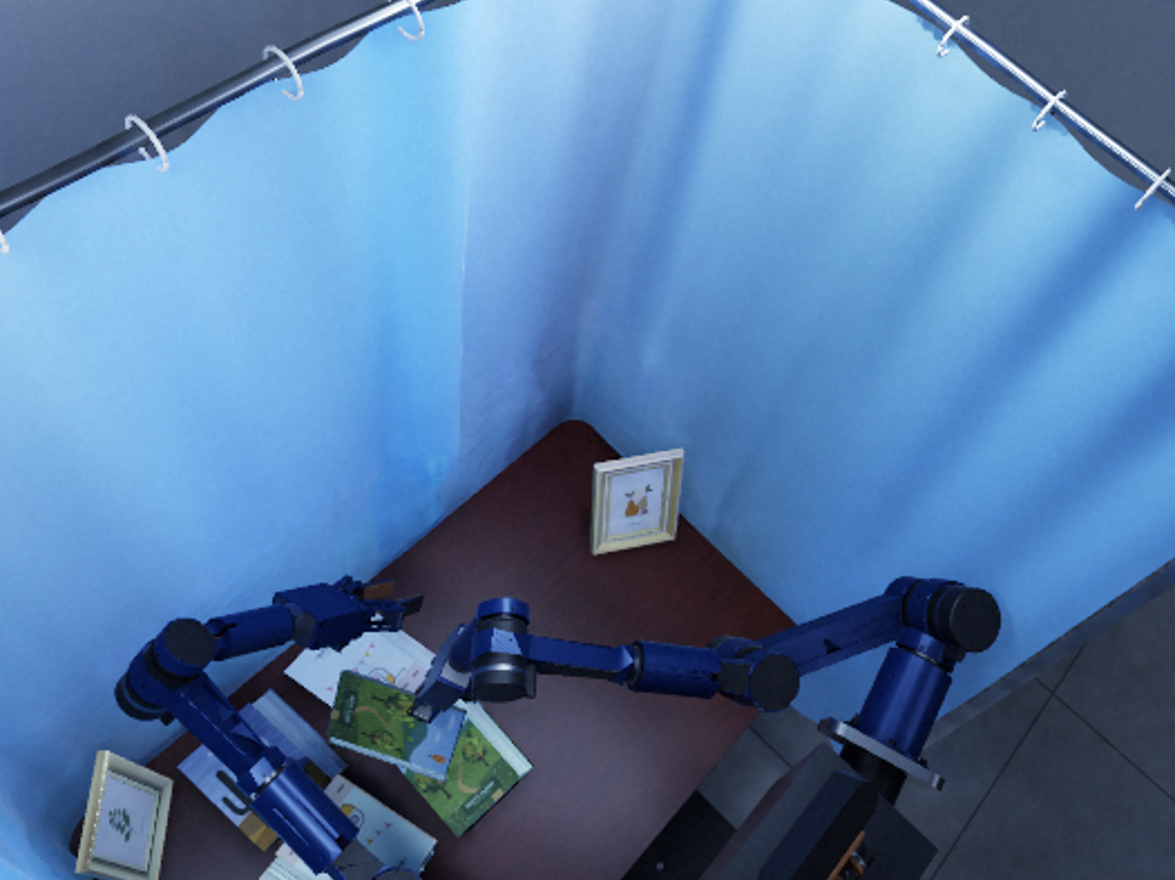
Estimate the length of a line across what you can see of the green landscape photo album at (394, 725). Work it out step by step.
Physical size ≈ 18.1 cm
Edge pixels: (333, 704), (455, 746)
Size in the image = √((455 - 333)² + (746 - 704)²) = 129 px
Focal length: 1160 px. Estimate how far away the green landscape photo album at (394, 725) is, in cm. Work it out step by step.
Distance = focal length · physical size / size in the image = 1160 · 18.1 / 129 = 162.8 cm
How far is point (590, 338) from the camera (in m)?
1.953
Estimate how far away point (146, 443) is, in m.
1.119
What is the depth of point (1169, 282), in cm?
111.7
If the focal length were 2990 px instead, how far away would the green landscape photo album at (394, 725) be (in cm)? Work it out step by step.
Distance = focal length · physical size / size in the image = 2990 · 18.1 / 129 = 419.5 cm
